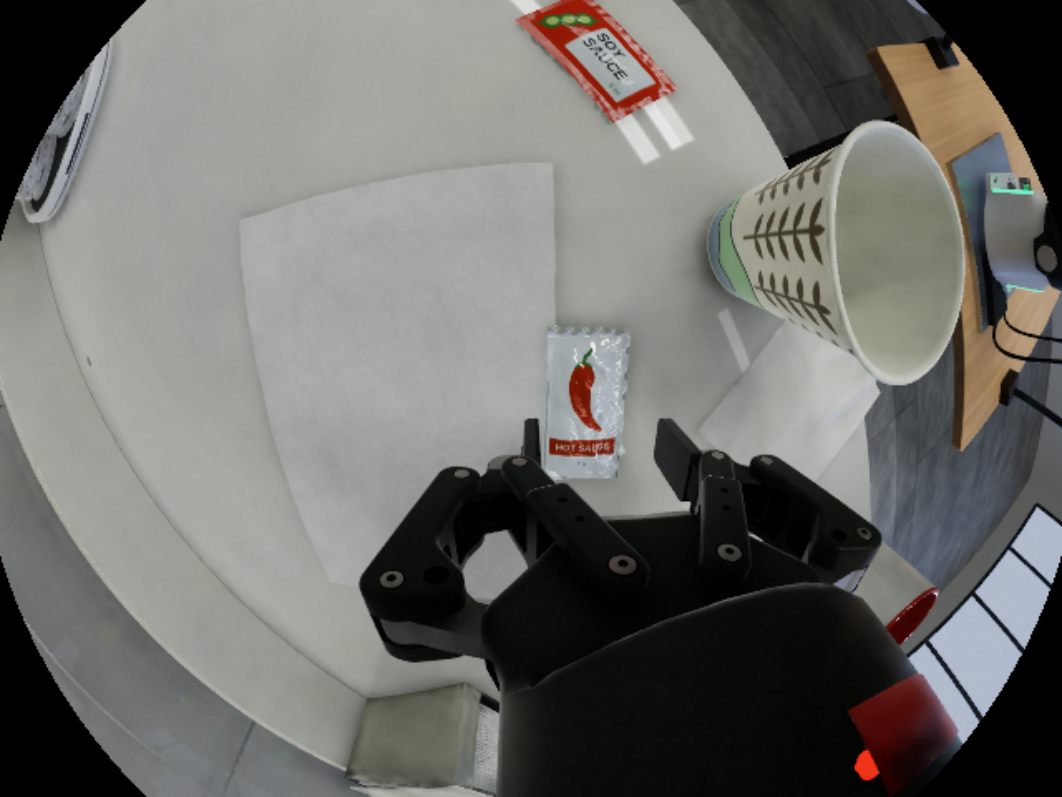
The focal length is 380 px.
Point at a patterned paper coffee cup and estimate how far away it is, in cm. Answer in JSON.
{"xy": [898, 248], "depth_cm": 10.3}
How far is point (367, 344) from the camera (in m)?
0.195
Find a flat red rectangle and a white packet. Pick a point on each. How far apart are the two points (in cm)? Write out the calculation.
Flat red rectangle: pixel (591, 57), depth ≈ 14.1 cm
White packet: pixel (586, 392), depth ≈ 19.9 cm
Offset across the image ≈ 17.5 cm
Depth offset = 19.9 - 14.1 = 5.8 cm
Distance = √(offset across the image² + depth offset²) = √(17.5² + 5.8²) = 18.4 cm
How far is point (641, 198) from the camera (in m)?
0.172
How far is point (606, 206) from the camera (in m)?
0.174
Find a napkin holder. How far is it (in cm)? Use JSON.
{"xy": [390, 744], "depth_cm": 25.9}
